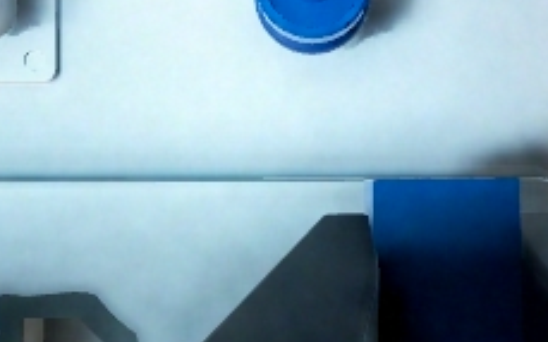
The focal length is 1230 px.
Which one is more in the foreground, pixel (343,295) or pixel (29,242)?
Answer: Pixel (343,295).
What distance separates pixel (281,233) from the camera (centimetres)? No need to be exact.
Answer: ~14 centimeters.
how far away is the small blue connector at (300,10) from the camera in this shot
In centimetres, please. No need to be exact.
Answer: ~13 centimeters.
